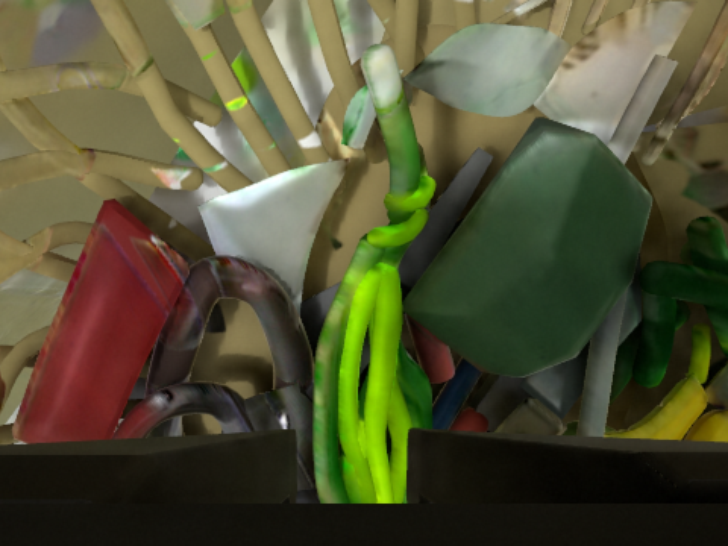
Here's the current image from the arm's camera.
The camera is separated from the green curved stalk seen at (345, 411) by 16.3 centimeters.
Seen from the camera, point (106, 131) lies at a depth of 56.5 centimeters.
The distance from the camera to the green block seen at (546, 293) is 14.3 centimeters.
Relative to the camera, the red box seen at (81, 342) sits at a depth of 15.0 centimeters.
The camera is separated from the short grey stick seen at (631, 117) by 16.5 centimeters.
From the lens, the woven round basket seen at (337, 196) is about 18.1 centimeters away.
